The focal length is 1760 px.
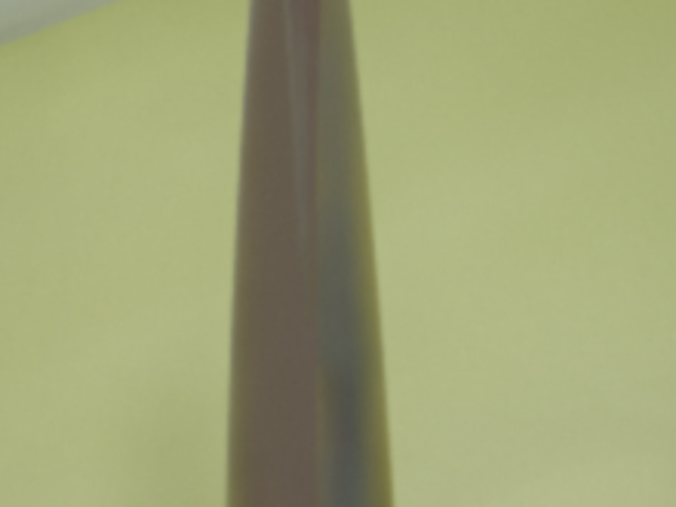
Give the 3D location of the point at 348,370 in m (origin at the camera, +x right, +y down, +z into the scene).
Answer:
(0.001, 0.009, 0.135)

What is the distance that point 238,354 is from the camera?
13.9 centimetres

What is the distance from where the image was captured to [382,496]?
0.427ft

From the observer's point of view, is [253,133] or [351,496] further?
[253,133]

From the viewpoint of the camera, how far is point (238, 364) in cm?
13.8

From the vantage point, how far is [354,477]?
129mm

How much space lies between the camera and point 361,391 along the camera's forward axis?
0.135m

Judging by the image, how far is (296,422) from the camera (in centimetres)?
13.0

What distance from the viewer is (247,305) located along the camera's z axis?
14.1 centimetres

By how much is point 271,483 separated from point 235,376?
1.3cm

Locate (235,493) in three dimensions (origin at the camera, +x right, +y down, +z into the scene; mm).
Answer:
(-8, 18, 130)

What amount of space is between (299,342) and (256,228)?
14 mm

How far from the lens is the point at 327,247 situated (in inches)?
5.56

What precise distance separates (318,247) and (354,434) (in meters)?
0.017

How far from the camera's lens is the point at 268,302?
0.455ft

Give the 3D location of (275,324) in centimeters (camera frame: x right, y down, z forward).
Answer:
(-0.5, 0.6, 13.7)

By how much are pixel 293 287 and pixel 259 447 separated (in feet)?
0.047

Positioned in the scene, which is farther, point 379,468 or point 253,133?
point 253,133
